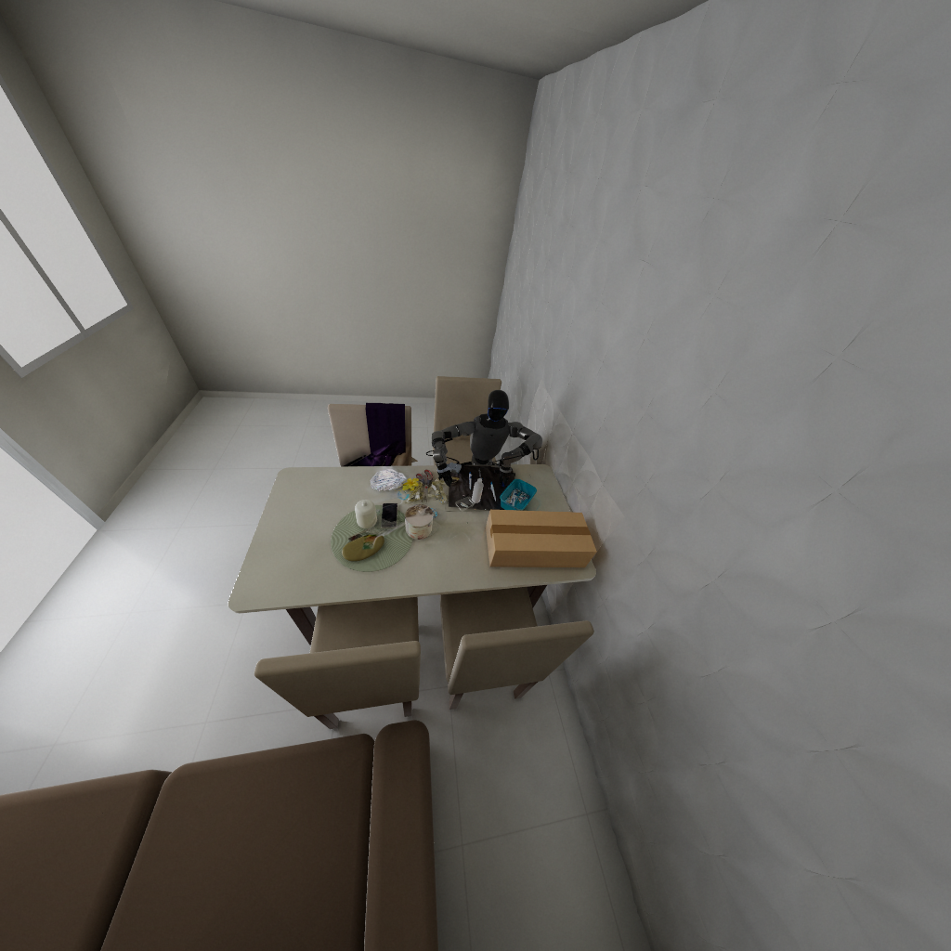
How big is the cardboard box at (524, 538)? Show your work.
Physical size ~ 50.0 cm
Edges: (486, 538), (592, 538)
Size in pixels = 592 - 486 = 106 px
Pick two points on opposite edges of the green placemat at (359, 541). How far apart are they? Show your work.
Physical size ~ 36.0 cm
Edges: (332, 533), (404, 554)
Size in pixels = sqrt((404 - 332)**2 + (554 - 533)**2) = 75 px
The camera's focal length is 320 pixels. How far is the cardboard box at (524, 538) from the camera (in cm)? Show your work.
Depth = focal length * physical size / size in pixels = 320 * 50.0 / 106 = 150.9 cm
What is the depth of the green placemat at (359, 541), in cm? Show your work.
Depth = focal length * physical size / size in pixels = 320 * 36.0 / 75 = 153.6 cm
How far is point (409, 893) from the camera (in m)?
0.925
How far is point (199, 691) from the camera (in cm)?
166.5
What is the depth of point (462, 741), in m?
1.662
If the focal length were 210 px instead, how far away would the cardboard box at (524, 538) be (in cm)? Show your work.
Depth = focal length * physical size / size in pixels = 210 * 50.0 / 106 = 99.1 cm
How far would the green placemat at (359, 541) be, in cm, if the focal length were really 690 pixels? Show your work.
Depth = focal length * physical size / size in pixels = 690 * 36.0 / 75 = 331.2 cm
